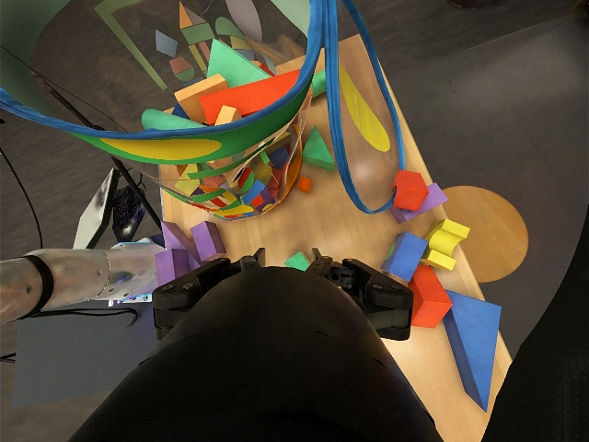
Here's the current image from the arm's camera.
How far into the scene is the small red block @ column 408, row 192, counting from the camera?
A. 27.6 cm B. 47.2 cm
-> A.
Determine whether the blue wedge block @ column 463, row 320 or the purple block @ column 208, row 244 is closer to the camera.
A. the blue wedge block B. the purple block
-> A.
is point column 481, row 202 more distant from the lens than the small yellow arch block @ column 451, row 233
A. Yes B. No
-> A.
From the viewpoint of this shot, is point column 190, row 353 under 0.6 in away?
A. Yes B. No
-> B.
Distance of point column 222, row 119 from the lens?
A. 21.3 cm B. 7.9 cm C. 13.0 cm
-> A.
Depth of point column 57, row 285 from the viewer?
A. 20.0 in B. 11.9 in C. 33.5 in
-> B.
